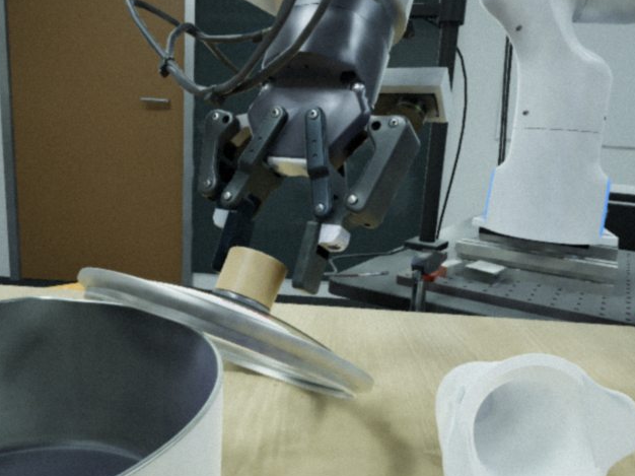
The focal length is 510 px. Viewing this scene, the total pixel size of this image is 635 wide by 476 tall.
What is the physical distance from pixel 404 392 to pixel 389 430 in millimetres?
50

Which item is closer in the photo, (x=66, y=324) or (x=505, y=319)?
(x=66, y=324)

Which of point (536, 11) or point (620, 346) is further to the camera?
point (536, 11)

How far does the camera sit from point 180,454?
142mm

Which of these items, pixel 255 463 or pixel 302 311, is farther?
pixel 302 311

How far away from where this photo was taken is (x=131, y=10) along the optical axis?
32.0 centimetres

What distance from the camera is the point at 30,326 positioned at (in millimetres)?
245

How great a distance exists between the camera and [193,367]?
0.728ft

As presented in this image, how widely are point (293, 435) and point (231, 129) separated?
0.188 m

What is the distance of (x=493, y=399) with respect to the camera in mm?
292

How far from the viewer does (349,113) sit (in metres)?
0.293

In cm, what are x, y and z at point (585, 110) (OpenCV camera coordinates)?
(32.9, -15.7, 63.1)

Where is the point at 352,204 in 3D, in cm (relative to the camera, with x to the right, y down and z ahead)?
(1.8, -1.8, 27.1)

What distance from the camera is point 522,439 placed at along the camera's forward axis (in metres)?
0.263

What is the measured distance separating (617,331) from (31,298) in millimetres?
489

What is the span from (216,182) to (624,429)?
24.7cm

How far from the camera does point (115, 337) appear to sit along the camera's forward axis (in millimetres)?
248
